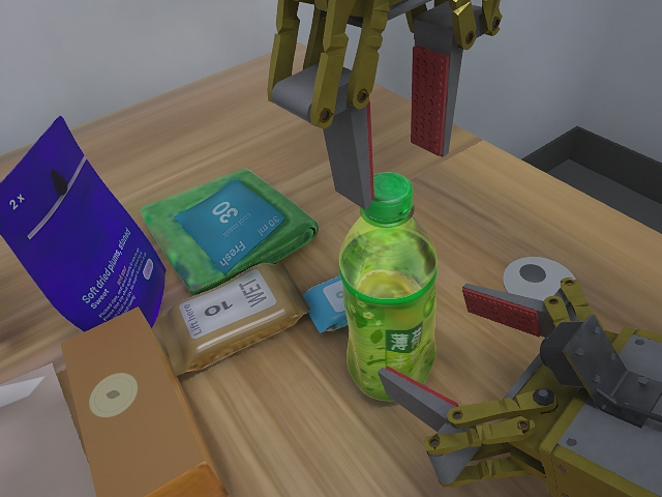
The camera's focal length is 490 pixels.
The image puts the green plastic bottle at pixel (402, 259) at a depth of 11.4 in.
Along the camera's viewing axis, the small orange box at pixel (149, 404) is 13.1 in out.
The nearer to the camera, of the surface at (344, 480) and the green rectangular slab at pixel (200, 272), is the surface at (344, 480).
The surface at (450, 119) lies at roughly 10.2 in from the camera.
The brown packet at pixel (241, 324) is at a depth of 17.0 in.
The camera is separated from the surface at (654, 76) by 58.1 in.
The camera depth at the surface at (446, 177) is 23.5 in.
